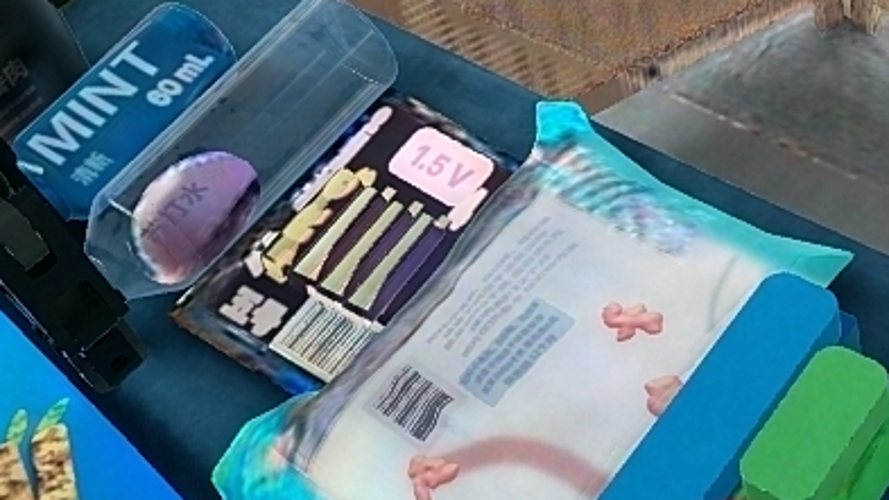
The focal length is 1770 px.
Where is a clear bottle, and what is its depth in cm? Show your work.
Position in the image: (333, 64)
Edge pixels: (192, 106), (280, 194)
Apparent size = √((280 − 192)² + (194 − 106)²) = 124 px
True size ≈ 5.0 cm
Depth = focal length × true size / apparent size = 1770 × 5.0 / 124 = 71.4 cm
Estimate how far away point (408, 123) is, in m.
0.76
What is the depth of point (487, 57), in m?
1.59
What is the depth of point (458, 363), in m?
0.61
